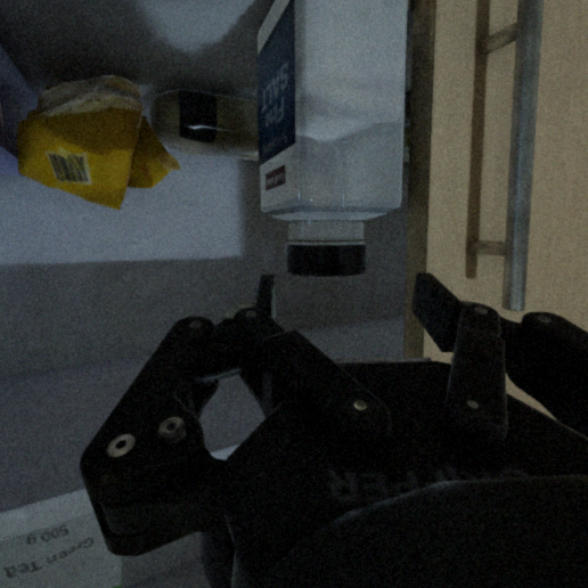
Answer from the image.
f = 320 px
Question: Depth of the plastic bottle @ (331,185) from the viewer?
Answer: 175 mm

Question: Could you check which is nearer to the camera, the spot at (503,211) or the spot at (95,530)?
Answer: the spot at (503,211)

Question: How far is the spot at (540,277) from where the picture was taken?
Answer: 261 mm

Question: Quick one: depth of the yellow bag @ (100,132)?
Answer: 220 mm

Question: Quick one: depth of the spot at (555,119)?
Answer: 240 mm

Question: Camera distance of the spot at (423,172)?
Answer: 199 mm

